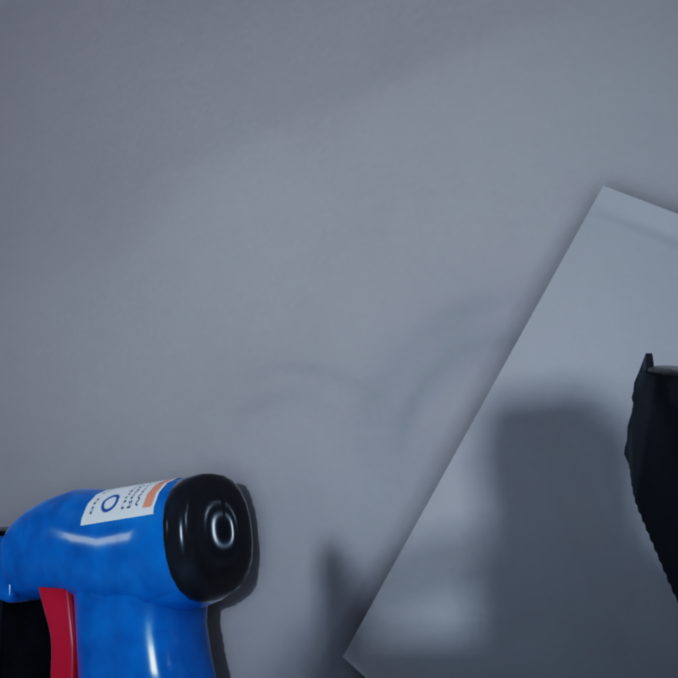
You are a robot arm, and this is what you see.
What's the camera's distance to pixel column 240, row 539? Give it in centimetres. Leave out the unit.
25.6
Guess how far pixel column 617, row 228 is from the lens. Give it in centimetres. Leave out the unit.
21.9
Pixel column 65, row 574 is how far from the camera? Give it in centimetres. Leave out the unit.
26.1
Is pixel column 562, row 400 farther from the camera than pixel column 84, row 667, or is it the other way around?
pixel column 84, row 667
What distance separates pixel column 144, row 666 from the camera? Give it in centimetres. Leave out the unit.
23.8
